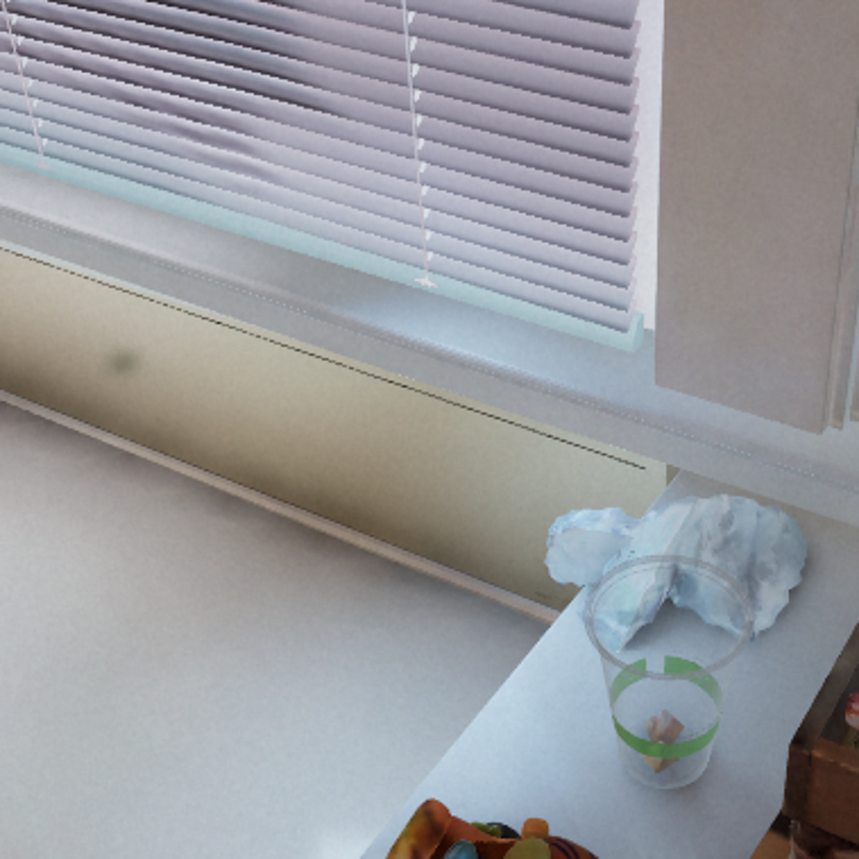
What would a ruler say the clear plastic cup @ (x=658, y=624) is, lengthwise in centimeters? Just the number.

11.9

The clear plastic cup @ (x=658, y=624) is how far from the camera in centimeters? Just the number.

78.6

